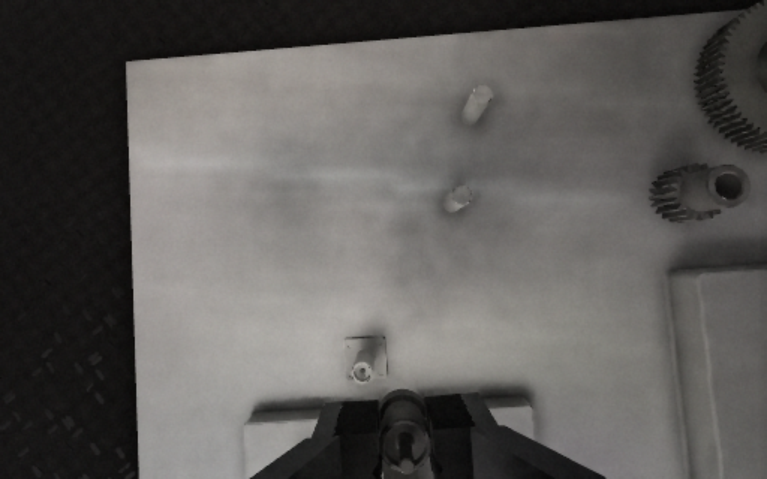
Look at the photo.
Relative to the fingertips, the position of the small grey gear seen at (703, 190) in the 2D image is higher.
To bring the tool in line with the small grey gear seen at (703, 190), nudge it right.
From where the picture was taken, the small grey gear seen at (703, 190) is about 11.1 cm away.
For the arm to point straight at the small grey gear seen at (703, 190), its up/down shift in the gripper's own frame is 6.9 cm up.
